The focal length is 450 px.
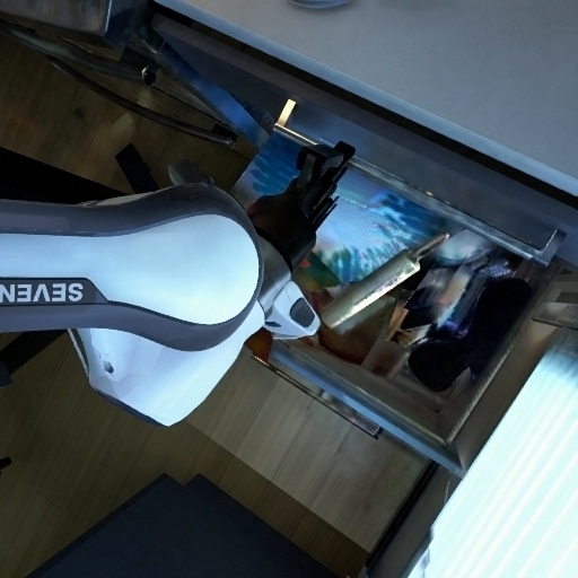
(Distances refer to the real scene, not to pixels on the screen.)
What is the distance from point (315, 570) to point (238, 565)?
10.59 inches

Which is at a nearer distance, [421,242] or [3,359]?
[421,242]

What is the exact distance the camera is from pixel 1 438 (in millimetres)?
1675

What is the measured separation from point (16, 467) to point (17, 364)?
438 millimetres

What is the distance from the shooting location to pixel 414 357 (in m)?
1.070

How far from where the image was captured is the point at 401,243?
101.8 cm

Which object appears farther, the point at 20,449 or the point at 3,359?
the point at 20,449

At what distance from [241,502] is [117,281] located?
1.383m

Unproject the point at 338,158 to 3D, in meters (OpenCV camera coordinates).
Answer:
(0.049, -0.130, 0.452)

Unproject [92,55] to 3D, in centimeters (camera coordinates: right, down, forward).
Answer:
(-29.1, -34.4, 66.7)

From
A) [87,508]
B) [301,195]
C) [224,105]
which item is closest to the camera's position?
[301,195]

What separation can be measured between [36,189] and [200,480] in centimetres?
101.3

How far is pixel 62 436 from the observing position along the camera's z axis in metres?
1.603

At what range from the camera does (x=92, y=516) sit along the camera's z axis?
1573mm

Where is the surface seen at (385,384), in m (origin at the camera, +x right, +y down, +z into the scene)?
(0.249, 0.246, 1.164)

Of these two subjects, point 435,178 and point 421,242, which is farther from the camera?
point 421,242

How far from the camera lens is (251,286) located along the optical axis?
267 mm

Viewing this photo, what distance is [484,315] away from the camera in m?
1.003

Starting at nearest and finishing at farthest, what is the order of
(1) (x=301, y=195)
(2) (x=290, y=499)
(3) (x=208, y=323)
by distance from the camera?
1. (3) (x=208, y=323)
2. (1) (x=301, y=195)
3. (2) (x=290, y=499)

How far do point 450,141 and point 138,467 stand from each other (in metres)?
1.426

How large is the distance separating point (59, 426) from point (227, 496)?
0.669 meters

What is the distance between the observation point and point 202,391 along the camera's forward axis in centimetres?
36.0

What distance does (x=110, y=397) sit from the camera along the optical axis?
326mm
